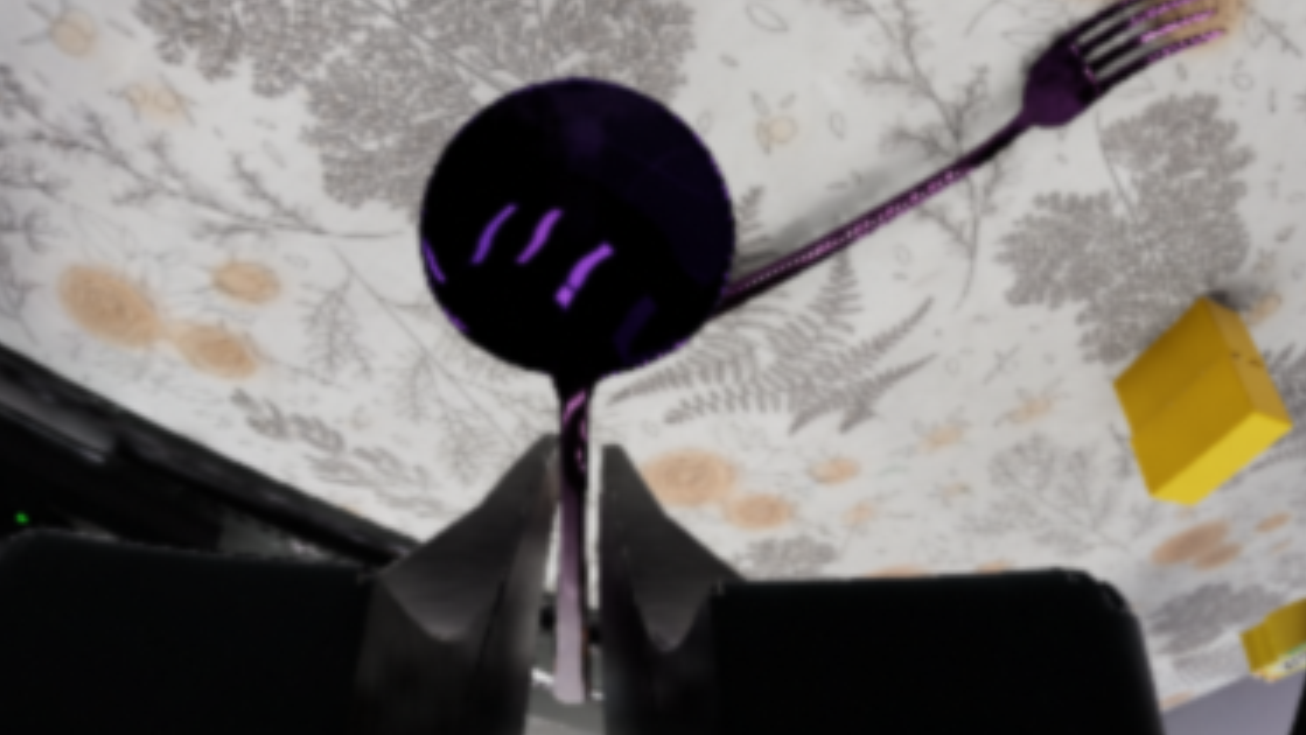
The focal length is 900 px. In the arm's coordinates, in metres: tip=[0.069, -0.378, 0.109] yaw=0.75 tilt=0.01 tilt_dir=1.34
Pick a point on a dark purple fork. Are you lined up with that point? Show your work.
Dark purple fork: at (1062, 85)
Going straight down, the gripper lands at: (586, 85)
Error right in the picture ≈ 0.119 m
Error up in the picture ≈ 0.013 m
Picture right, in the arm's axes = (cos(yaw), sin(yaw)) = (cos(0.75), sin(0.75)) = (0.732, 0.682)
Picture up, in the arm's axes = (-sin(yaw), cos(yaw)) = (-0.682, 0.732)
Move = error right × picture right + error up × picture up = 0.119 × (0.732, 0.682) + 0.013 × (-0.682, 0.732) = (0.078, 0.091) m
New position = tip + move = (0.069, -0.378) + (0.078, 0.091) = (0.147, -0.287) m
Distance to move = √(0.078² + 0.091²) = 0.120 m
Lined up (within 0.02 m)? 0.120 ≥ 0.02, so no
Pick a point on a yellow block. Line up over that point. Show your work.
Yellow block: at (1188, 449)
Going straight down, the gripper lands at: (586, 85)
Error right in the picture ≈ 0.199 m
Error up in the picture ≈ -0.087 m
Picture right, in the arm's axes = (cos(yaw), sin(yaw)) = (cos(0.75), sin(0.75)) = (0.732, 0.682)
Picture up, in the arm's axes = (-sin(yaw), cos(yaw)) = (-0.682, 0.732)
Move = error right × picture right + error up × picture up = 0.199 × (0.732, 0.682) + (-0.087) × (-0.682, 0.732) = (0.205, 0.072) m
New position = tip + move = (0.069, -0.378) + (0.205, 0.072) = (0.274, -0.306) m
Distance to move = √(0.205² + 0.072²) = 0.217 m
Lined up to begin with (within 0.02 m)? 0.217 ≥ 0.02, so no
